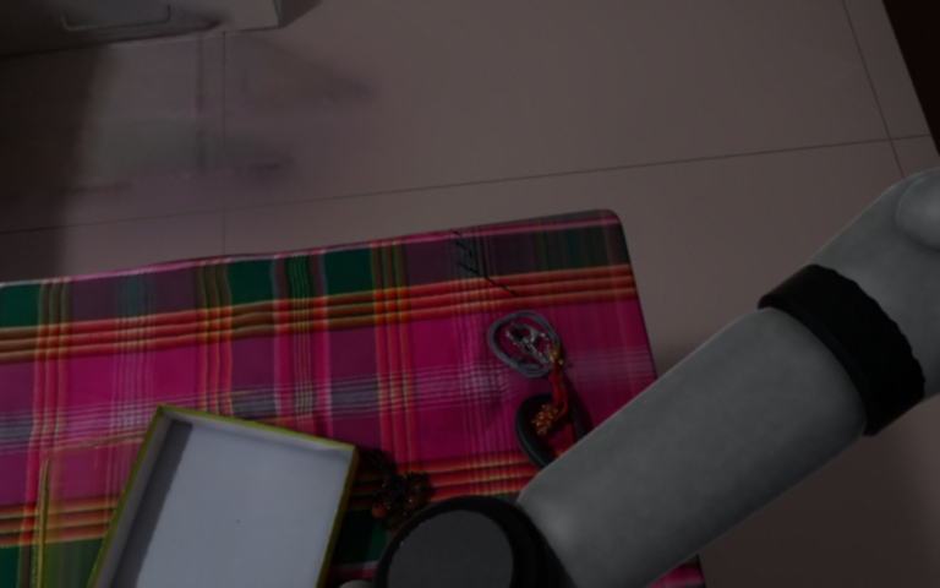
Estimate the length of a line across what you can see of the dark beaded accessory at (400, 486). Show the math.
Actual size ≈ 3.5 cm
Edges: (378, 490), (425, 483)
Size in the image = √((425 - 378)² + (490 - 483)²) = 48 px
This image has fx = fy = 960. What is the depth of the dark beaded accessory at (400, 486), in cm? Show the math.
Distance = focal length · actual size / size in the image = 960 · 3.5 / 48 = 70.0 cm
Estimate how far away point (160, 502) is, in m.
0.714
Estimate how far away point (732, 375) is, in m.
0.330
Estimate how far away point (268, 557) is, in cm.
69.5
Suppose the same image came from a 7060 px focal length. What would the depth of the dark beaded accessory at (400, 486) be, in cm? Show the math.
Distance = focal length · actual size / size in the image = 7060 · 3.5 / 48 = 514.8 cm
